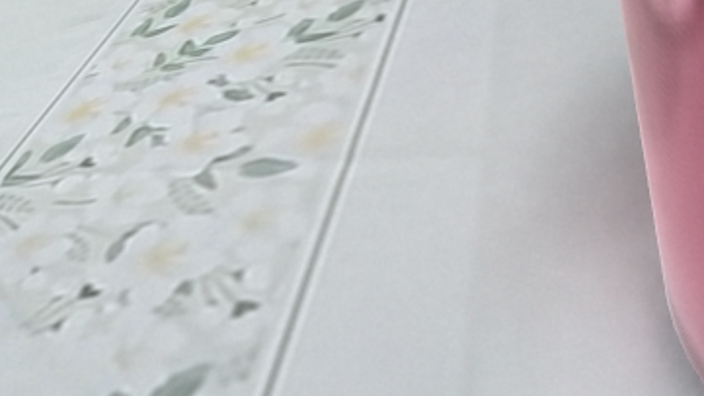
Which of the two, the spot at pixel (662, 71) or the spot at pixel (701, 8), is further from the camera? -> spot at pixel (662, 71)
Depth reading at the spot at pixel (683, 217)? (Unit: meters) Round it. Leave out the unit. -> 0.18
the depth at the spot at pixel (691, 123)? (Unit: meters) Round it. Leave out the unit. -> 0.15
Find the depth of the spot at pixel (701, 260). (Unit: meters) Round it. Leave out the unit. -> 0.18
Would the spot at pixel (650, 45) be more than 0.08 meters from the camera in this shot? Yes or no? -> yes
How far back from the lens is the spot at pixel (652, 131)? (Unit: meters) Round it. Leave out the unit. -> 0.18
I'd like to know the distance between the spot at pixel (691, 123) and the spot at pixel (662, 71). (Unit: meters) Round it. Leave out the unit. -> 0.01
